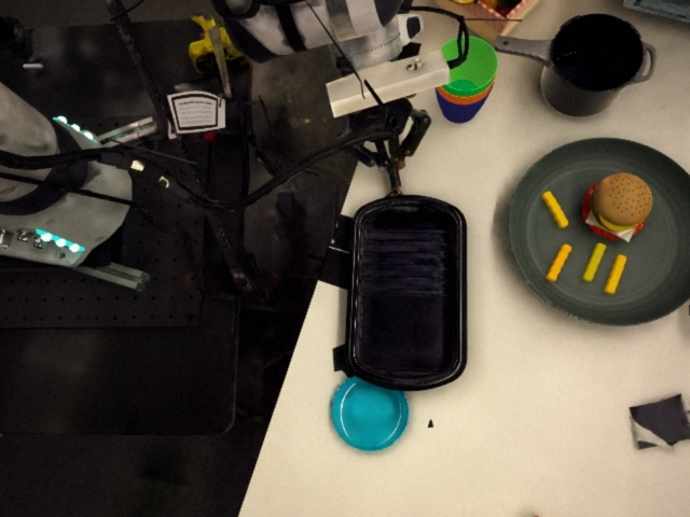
measured depth of the black baking tray at (427, 276) - 75.1 centimetres
viewer distance to the teal plate at (383, 416) - 71.5 centimetres
estimated depth of the blue cup at (447, 110) - 75.6 centimetres
depth gap the black pot at (587, 44) vs the dark crumpled rectangle at (654, 420) - 11.1 centimetres
depth of the orange cup at (477, 98) - 71.4 centimetres
